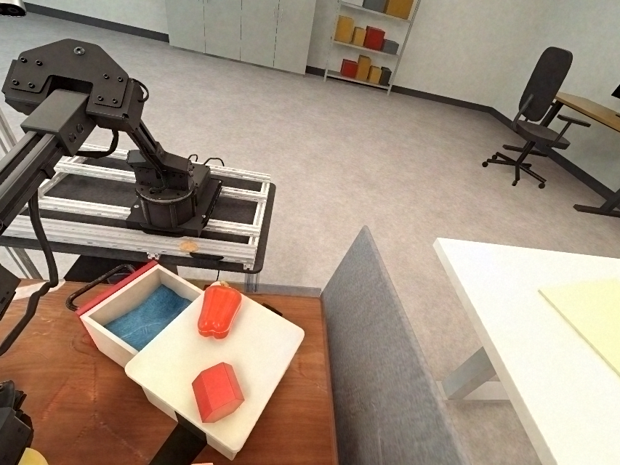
Query: What distance is the surface at 134,386 from the camera at? Measure in centimeters.
Result: 40.4 cm
Query: Now determine: the drawer at 136,287 or the surface at 594,259, which is farther from the camera?
Result: The surface at 594,259
Query: Tell me which of the surface at 238,350 and the red hexagonal block at 226,391 is more distant from the lens.
Result: The surface at 238,350
Query: How far into the scene is the surface at 608,434, counting from the camera? Measure in centimeters.
Result: 40.6 cm
Query: How far away from the viewer does the surface at 52,182 sit? Measure in centimeters.
Result: 70.4 cm
Query: Which is closest to the camera between the surface at 478,440 and the surface at 174,325?
Result: The surface at 174,325
